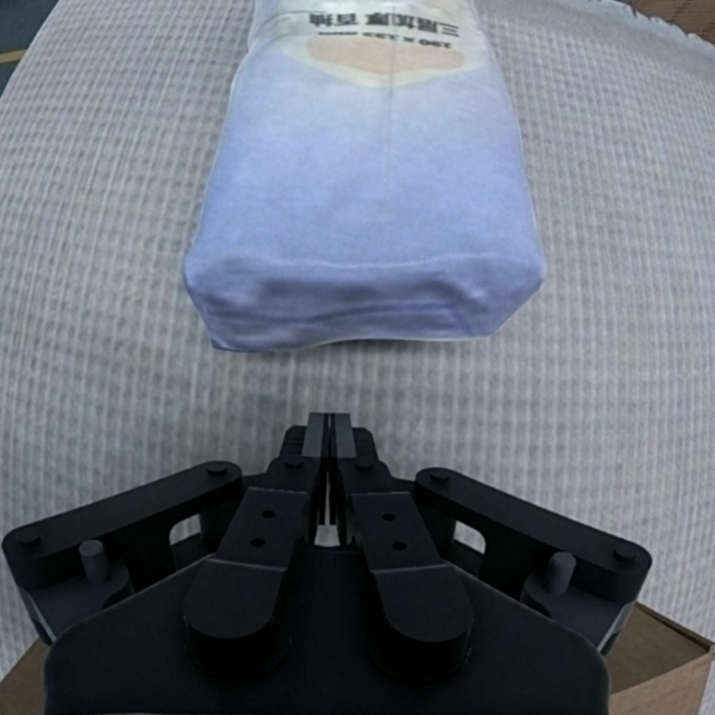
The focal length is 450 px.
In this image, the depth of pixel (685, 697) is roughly 4 inches.
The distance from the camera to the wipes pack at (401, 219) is 5 inches.
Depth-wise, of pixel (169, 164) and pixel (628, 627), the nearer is pixel (628, 627).
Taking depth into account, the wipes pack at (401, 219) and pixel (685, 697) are 8 inches apart.
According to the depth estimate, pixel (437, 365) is 8 inches from the camera.
